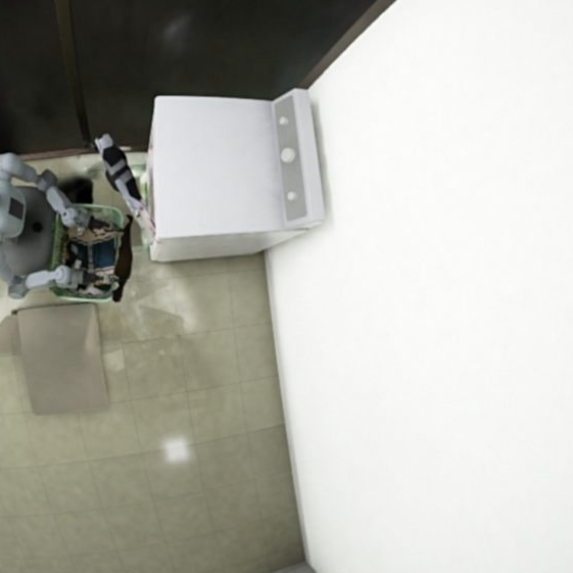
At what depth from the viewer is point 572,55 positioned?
60.5cm

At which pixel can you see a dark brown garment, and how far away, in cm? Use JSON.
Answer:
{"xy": [126, 266], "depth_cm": 178.6}

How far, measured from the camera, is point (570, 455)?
2.395 ft

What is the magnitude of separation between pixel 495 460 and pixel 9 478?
283.3cm

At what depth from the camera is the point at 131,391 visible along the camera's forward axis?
2272 mm

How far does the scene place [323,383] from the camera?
205.7cm

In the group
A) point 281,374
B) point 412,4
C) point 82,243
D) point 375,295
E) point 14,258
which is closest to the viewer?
point 412,4

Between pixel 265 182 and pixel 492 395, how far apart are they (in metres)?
1.31

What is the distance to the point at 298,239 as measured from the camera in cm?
216.0

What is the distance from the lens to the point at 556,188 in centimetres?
74.5

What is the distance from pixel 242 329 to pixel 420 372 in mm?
1513

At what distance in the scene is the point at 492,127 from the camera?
2.926ft

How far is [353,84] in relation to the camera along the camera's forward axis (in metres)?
1.48

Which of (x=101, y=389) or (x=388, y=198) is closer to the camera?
(x=388, y=198)

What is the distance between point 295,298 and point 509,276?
1.48 metres

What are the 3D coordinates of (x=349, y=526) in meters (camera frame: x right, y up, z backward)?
(0.363, -1.437, -1.913)

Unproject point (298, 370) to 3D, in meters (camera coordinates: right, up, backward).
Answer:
(0.076, -0.534, -2.358)

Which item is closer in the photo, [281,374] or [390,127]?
[390,127]

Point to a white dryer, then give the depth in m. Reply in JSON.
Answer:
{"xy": [259, 168], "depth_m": 1.706}
